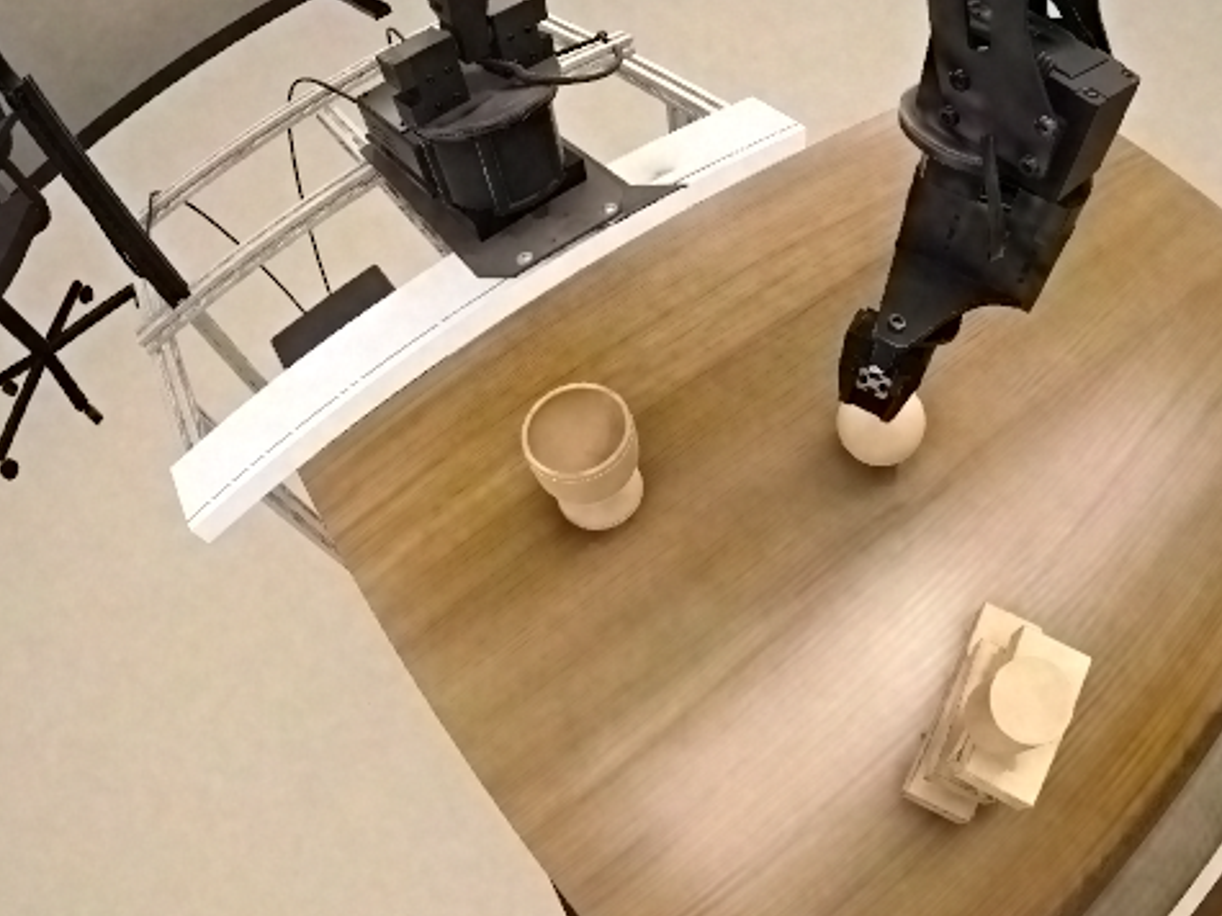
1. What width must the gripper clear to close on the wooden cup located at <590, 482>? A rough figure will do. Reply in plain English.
Approximately 4 centimetres.
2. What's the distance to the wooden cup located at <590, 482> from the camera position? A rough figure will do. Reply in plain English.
Somewhere near 28 centimetres.
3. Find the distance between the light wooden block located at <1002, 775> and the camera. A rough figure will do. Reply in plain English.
I'd say 23 centimetres.
